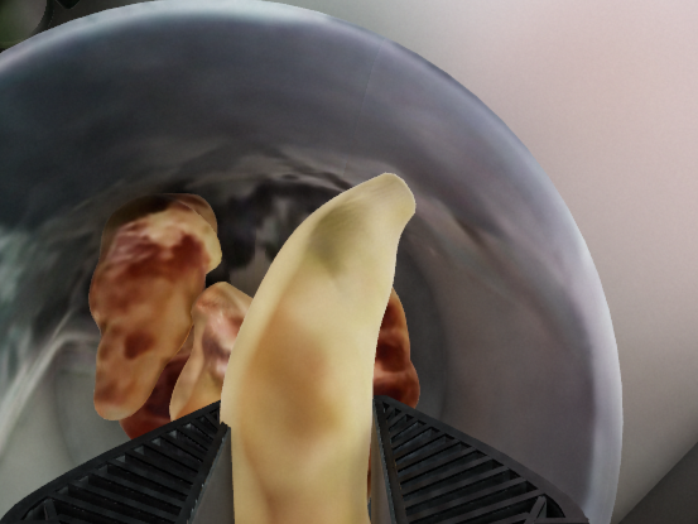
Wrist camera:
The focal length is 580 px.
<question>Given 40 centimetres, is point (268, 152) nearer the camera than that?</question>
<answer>Yes</answer>
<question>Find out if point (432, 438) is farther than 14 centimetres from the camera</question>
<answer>No</answer>
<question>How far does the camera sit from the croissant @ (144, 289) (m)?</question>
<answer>0.21</answer>
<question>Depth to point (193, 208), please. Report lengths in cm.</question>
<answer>24</answer>
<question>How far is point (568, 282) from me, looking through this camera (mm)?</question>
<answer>158</answer>
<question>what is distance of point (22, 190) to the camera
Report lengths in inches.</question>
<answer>8</answer>
